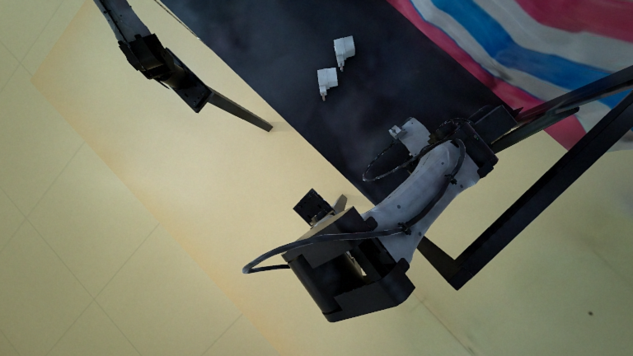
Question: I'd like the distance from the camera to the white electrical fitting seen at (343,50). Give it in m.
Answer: 0.609

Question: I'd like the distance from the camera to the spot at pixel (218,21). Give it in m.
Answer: 0.706

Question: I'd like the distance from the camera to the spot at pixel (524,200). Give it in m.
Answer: 0.314

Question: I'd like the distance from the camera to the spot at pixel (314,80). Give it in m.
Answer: 0.664

